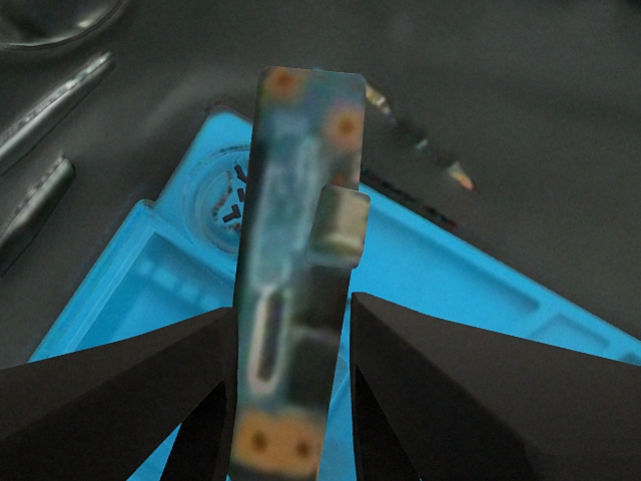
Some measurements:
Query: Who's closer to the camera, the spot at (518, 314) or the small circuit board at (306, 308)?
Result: The small circuit board at (306, 308)
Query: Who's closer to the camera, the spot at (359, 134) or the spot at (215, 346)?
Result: The spot at (215, 346)
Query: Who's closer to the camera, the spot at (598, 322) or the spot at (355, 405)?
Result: The spot at (355, 405)
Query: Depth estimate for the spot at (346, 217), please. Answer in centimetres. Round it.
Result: ~10 cm
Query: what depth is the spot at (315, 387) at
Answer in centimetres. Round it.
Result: ~10 cm
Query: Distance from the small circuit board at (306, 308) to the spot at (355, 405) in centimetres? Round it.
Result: ~2 cm
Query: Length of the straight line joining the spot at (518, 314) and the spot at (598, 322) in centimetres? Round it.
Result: ~3 cm
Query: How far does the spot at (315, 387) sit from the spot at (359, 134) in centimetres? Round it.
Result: ~5 cm
